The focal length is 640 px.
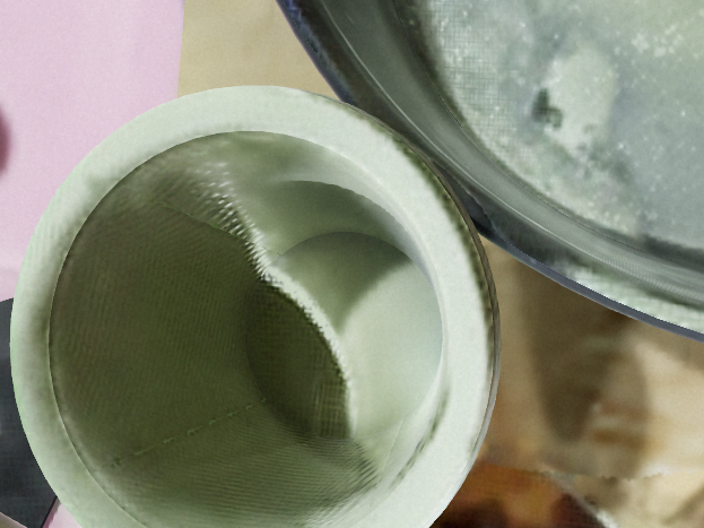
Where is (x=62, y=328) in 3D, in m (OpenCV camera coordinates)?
(-0.044, 0.010, 0.107)

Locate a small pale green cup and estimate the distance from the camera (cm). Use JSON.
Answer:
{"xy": [193, 266], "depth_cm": 13.3}

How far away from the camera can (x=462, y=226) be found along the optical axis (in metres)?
0.090

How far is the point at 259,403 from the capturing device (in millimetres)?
151

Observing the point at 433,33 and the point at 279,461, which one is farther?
the point at 433,33

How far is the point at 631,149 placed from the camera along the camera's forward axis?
5.95 inches

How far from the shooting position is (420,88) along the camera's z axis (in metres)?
0.146

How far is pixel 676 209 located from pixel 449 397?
9.3cm

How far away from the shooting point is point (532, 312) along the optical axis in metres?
0.156

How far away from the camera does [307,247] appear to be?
0.156m

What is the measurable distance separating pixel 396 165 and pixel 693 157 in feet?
0.307

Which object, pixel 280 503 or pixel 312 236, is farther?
pixel 312 236

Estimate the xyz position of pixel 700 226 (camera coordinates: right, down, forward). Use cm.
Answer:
(8.3, -0.9, 14.6)

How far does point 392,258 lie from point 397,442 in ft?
0.150

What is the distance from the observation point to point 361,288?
6.02 inches

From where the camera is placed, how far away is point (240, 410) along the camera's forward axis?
0.469ft

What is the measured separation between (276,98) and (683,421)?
119 mm

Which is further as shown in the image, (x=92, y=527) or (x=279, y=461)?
(x=279, y=461)
